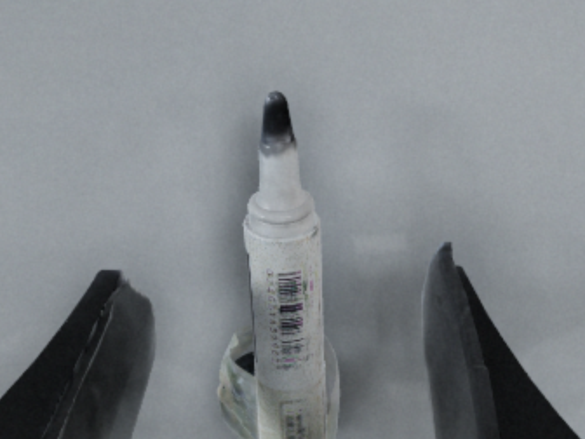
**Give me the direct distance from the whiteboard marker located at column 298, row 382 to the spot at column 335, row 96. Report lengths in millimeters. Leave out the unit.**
58

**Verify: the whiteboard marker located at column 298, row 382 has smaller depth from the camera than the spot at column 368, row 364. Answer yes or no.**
Yes.

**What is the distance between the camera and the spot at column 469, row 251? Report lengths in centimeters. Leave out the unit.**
15.9

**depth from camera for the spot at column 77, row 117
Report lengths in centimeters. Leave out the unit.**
14.4

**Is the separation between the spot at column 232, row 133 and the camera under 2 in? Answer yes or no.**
No.

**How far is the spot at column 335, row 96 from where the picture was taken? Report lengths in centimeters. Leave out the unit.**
14.0

